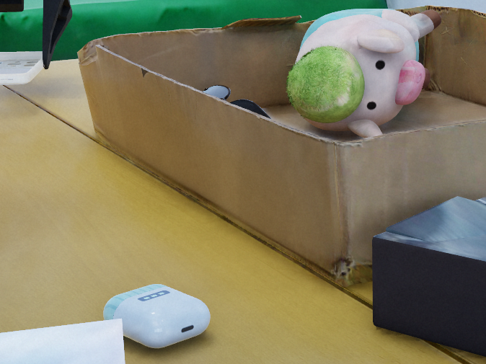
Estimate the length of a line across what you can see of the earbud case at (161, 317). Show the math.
Real size: about 4.9 cm
Edges: (111, 297), (200, 334)
Apparent size = sqrt((200 - 111)^2 + (334 - 297)^2) = 96 px
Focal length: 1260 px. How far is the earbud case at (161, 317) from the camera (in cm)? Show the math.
Depth = focal length * real size / apparent size = 1260 * 4.9 / 96 = 64.3 cm
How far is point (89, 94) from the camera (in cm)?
107.3
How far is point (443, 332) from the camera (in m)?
0.615
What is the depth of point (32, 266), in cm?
76.0
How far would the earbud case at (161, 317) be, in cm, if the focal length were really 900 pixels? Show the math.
Depth = focal length * real size / apparent size = 900 * 4.9 / 96 = 45.9 cm
